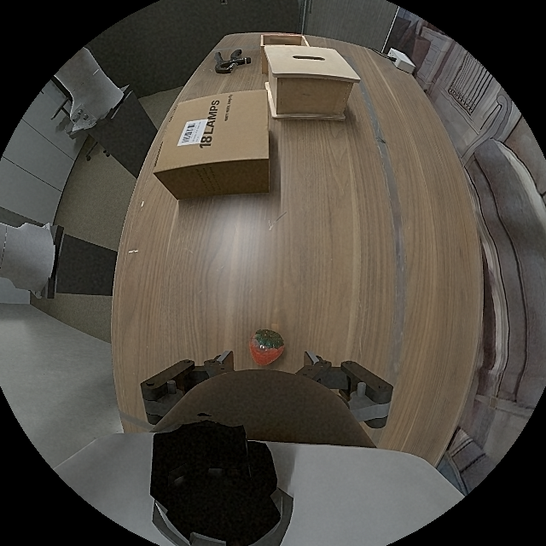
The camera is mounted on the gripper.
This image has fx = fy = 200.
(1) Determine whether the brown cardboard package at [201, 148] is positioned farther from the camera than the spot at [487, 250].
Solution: nope
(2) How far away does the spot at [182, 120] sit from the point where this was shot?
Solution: That's 21.7 centimetres.
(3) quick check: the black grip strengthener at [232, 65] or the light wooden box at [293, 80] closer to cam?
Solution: The light wooden box sits closer.
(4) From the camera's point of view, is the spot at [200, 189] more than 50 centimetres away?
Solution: nope
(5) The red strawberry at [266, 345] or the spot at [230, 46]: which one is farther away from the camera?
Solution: the spot at [230, 46]
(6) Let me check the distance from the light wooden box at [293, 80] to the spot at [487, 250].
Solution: That's roughly 53.0 centimetres.
